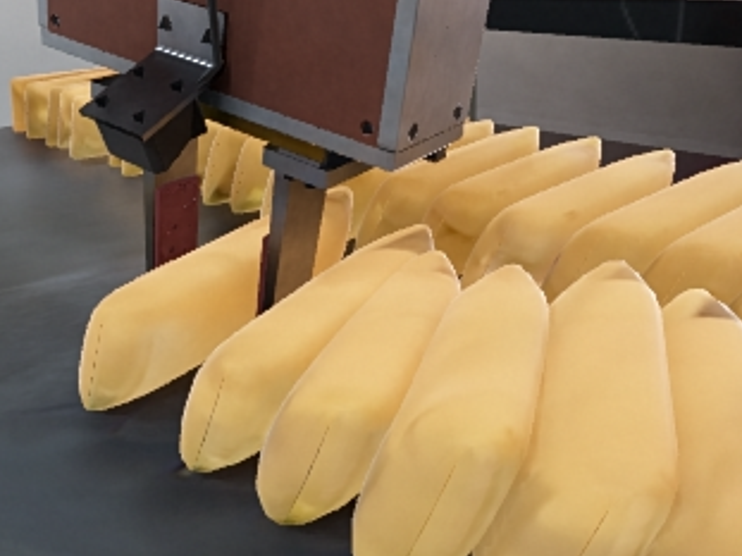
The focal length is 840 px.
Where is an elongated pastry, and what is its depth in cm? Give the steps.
Pixel: (621, 418)
Edges: (530, 443), (677, 489)
Apparent span = √((677 - 530)² + (489 - 443)²) = 154 px
Real span ≈ 3.2 cm
Distance = focal length · real span / apparent span = 840 · 3.2 / 154 = 17.5 cm
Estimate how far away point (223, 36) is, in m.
0.25
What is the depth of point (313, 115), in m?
0.24
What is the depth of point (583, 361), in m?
0.21
